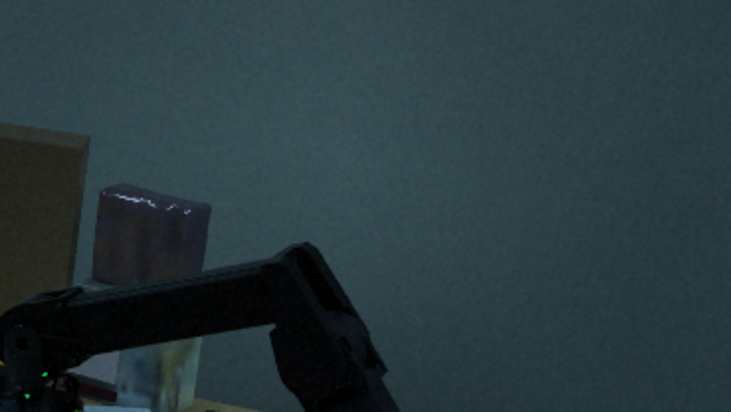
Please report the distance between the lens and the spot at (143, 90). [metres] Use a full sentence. From where the picture was taken, the spot at (143, 90) is about 4.53 m away.
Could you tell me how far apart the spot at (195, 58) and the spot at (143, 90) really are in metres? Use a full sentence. The vector from the spot at (195, 58) to the spot at (143, 90) has a length of 0.08 m.
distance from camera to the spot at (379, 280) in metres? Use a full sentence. From where the picture was taken, the spot at (379, 280) is about 4.50 m away.
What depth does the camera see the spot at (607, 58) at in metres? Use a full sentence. By my estimate, the spot at (607, 58) is 4.38 m from the camera.
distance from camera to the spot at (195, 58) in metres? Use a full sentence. The spot at (195, 58) lies at roughly 4.51 m from the camera.
